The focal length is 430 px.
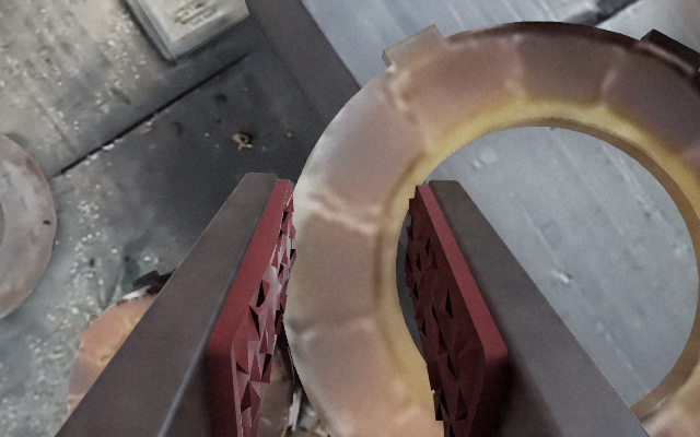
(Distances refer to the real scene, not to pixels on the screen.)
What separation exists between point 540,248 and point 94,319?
180 mm

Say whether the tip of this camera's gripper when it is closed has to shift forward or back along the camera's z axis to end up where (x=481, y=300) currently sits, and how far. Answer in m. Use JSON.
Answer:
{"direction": "back", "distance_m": 0.032}

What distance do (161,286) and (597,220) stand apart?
0.169 m

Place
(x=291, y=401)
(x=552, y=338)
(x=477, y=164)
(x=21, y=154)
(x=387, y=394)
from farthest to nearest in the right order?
(x=21, y=154) > (x=291, y=401) > (x=477, y=164) > (x=387, y=394) > (x=552, y=338)

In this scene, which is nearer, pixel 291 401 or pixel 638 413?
pixel 638 413

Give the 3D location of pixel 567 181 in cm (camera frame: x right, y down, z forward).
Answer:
(6.2, -1.1, 12.2)

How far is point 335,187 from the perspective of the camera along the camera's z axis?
3.08 inches

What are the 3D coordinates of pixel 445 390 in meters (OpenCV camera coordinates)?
(0.011, 0.019, 0.047)

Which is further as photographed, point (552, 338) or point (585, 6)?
point (585, 6)

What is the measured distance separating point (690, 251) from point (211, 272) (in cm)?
13.6

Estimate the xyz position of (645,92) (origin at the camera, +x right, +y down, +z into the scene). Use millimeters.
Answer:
(57, -24, 82)

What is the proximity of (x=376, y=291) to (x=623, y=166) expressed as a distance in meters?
0.093

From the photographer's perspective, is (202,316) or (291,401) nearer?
(202,316)

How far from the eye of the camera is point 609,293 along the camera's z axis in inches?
4.69

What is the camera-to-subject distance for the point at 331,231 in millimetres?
77

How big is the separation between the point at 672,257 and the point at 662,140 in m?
0.057

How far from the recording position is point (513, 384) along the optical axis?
0.034 meters

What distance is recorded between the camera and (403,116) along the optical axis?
0.080 m

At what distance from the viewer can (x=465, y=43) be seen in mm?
82

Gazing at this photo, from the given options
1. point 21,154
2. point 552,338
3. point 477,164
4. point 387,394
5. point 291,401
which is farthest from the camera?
point 21,154

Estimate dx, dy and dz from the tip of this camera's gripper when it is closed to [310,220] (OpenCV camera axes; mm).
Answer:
(-7, -1, 3)

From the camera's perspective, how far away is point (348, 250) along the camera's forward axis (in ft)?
0.252

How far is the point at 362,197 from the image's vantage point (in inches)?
3.07

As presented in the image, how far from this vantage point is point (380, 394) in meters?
0.074

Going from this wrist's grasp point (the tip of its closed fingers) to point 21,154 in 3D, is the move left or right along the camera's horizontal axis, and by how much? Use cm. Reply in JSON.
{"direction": "left", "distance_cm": 16.2}

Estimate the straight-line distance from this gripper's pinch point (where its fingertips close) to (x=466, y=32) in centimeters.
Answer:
4.4

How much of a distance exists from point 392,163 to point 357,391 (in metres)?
0.041
